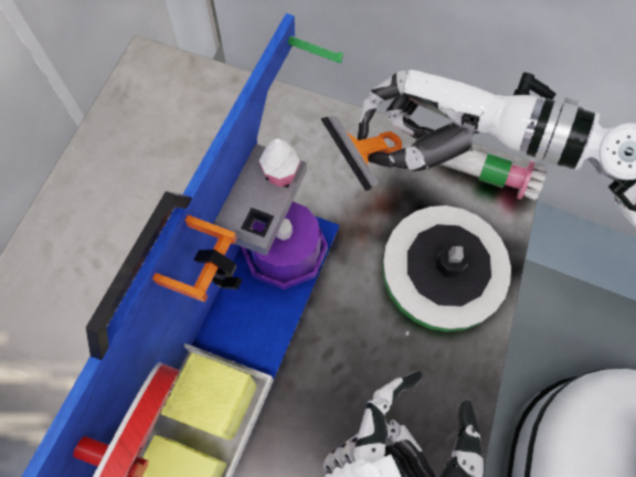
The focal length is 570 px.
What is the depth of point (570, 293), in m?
1.46
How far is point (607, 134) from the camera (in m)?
0.51
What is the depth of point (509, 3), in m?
1.02
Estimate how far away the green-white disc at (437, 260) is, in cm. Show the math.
True size ≈ 14.0 cm
Edge pixels: (399, 222), (491, 314)
Size in pixels = √((491 - 399)² + (314 - 222)²) = 130 px
Depth = focal length · true size / size in pixels = 570 · 14.0 / 130 = 61.4 cm
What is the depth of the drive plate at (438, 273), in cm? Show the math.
True size ≈ 9.2 cm
Edge pixels: (407, 265), (491, 265)
Size in pixels = 491 - 407 = 84 px
Depth = focal length · true size / size in pixels = 570 · 9.2 / 84 = 62.4 cm
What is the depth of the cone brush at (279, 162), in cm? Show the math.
True size ≈ 3.1 cm
Edge pixels: (262, 154), (296, 171)
Size in pixels = √((296 - 262)² + (171 - 154)²) = 38 px
Depth = focal length · true size / size in pixels = 570 · 3.1 / 38 = 46.5 cm
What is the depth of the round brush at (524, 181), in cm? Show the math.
True size ≈ 4.7 cm
Edge pixels: (518, 198), (532, 160)
Size in pixels = √((532 - 518)² + (198 - 160)²) = 40 px
Depth = focal length · true size / size in pixels = 570 · 4.7 / 40 = 67.0 cm
